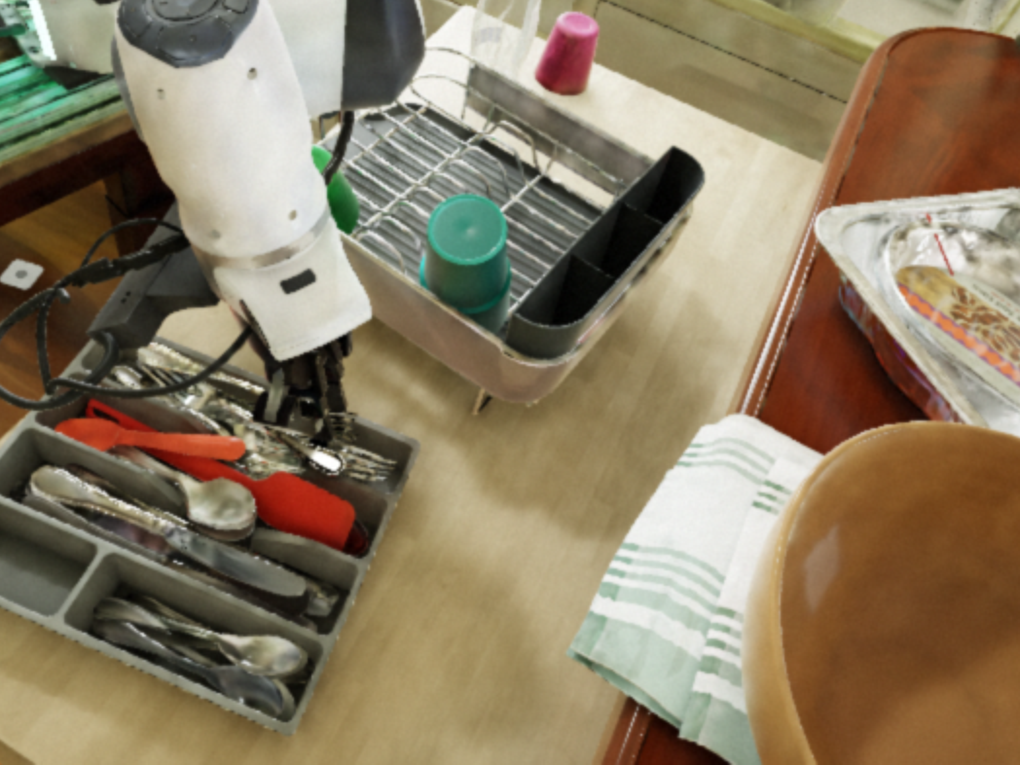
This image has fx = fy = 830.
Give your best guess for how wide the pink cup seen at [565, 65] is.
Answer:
Around 6.7 centimetres, I'd say.
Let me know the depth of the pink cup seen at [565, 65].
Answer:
Somewhere near 108.3 centimetres.
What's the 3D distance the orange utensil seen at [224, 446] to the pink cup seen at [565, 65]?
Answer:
It comes to 69.9 centimetres.
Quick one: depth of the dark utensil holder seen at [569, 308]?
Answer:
The dark utensil holder seen at [569, 308] sits about 77.7 centimetres away.
